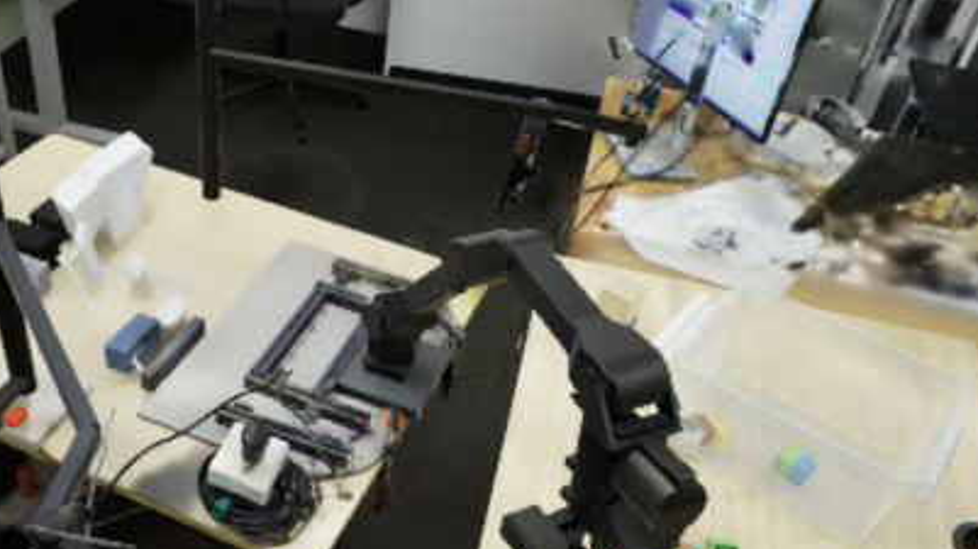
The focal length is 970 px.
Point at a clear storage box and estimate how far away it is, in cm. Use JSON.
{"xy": [864, 423], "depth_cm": 135.2}
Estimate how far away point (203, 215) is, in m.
1.717
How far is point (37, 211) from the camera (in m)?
1.601
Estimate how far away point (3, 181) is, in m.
1.761
